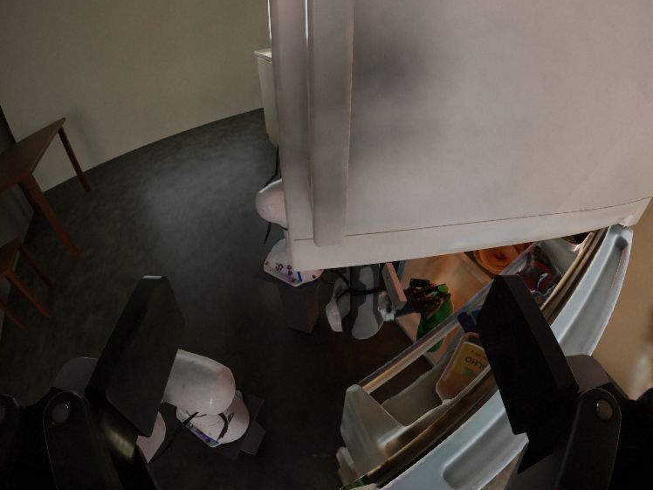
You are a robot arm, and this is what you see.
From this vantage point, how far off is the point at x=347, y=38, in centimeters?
11.6
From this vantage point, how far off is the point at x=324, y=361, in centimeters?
130.9
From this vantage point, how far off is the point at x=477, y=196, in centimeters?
24.9
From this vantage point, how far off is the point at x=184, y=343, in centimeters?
136.8
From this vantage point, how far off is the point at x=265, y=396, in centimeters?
119.4
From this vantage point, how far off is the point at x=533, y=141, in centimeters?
21.3
